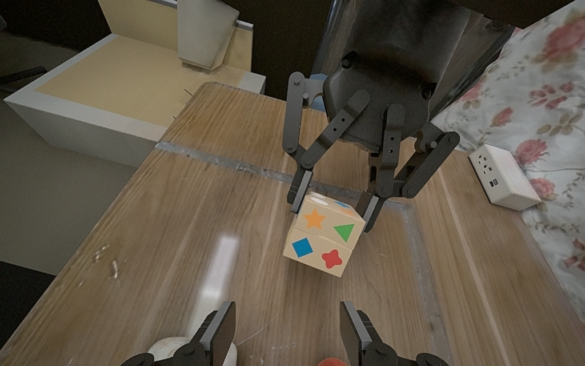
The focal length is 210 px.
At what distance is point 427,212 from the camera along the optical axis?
39.1cm

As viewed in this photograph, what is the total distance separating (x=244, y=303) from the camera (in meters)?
0.25

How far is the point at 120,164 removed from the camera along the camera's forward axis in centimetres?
124.4

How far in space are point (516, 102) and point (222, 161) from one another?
649 millimetres

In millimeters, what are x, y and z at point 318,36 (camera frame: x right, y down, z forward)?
(177, -1000, 1417)

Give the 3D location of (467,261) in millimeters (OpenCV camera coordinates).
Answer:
(294, 131, 350)

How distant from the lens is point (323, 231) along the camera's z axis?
157mm

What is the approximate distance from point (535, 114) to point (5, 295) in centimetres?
112.3

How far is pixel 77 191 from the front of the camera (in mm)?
1108

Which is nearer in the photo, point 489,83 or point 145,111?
point 489,83

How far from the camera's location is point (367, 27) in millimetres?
135

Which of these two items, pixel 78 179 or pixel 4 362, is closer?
pixel 4 362

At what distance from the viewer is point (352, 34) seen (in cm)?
14.7

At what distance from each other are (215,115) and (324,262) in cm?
36.6

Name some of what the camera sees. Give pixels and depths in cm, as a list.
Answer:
- white box (505, 179): 42.5 cm
- off-white tapered block (204, 48): 129.1 cm
- wooden puzzle cube (331, 227): 15.6 cm

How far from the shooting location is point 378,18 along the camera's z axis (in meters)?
0.13

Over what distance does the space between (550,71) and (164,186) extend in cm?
74.9

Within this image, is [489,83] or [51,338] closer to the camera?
[51,338]
